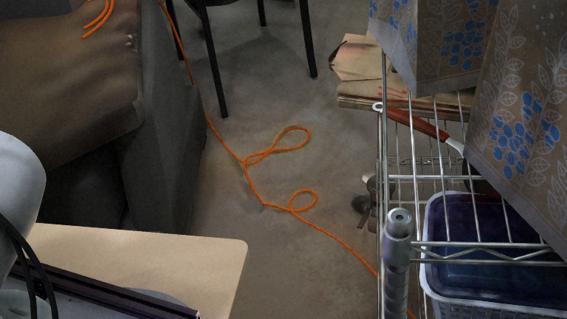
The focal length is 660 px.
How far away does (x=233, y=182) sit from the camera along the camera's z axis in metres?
2.16

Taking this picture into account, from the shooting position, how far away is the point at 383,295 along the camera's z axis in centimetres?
97.5

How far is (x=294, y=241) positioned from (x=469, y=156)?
126.1 cm

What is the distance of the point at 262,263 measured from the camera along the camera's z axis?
1905mm

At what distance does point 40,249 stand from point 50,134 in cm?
44.4

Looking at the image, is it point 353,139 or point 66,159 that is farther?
point 353,139

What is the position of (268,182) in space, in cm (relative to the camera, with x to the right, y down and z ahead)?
(-4.9, 7.6, 214.4)

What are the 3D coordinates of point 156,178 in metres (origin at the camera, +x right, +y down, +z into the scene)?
(-0.313, 0.047, 1.628)

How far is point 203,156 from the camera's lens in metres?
2.27

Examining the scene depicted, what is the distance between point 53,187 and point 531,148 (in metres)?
1.22

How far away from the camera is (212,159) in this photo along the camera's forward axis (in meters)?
2.25

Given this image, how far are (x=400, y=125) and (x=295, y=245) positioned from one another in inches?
24.77

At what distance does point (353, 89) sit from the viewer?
4.295 feet

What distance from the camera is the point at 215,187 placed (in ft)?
7.06

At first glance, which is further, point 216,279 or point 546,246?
point 216,279

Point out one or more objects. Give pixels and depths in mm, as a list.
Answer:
- white plastic basket [446,313]: 883 mm

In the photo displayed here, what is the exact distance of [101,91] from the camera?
1.50 meters

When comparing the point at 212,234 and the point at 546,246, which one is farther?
the point at 212,234
